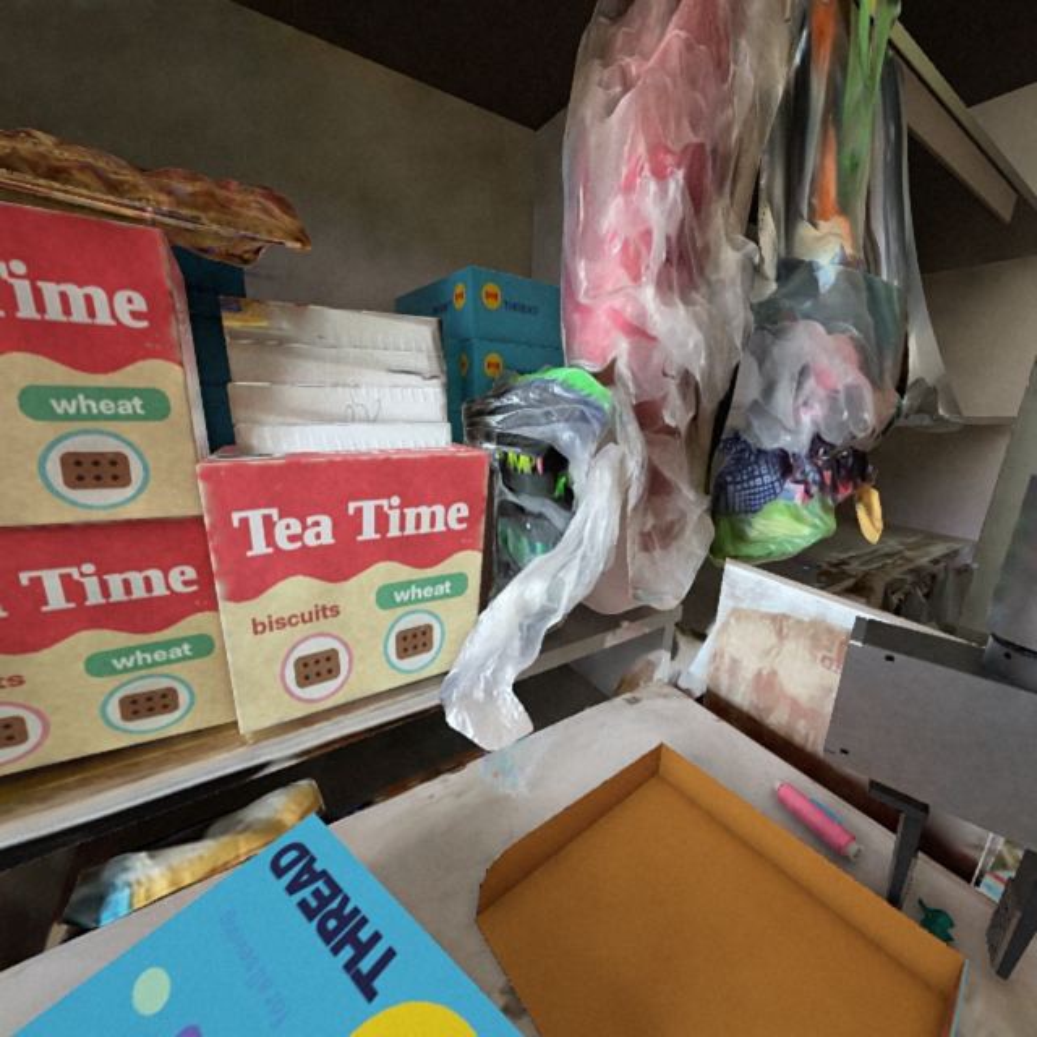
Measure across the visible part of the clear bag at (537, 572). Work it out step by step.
Real size: about 29.8 cm
Endpoints: (523, 737), (555, 366)
Size in pixels = sqrt((555 - 523)^2 + (737 - 366)^2) = 372 px
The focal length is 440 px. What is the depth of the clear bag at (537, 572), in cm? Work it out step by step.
Distance from the camera = focal length * real size / size in pixels = 440 * 29.8 / 372 = 35.2 cm
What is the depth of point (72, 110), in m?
0.418
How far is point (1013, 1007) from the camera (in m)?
0.239
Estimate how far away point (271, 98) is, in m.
0.493
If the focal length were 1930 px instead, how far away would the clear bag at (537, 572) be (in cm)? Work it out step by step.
Distance from the camera = focal length * real size / size in pixels = 1930 * 29.8 / 372 = 154.6 cm
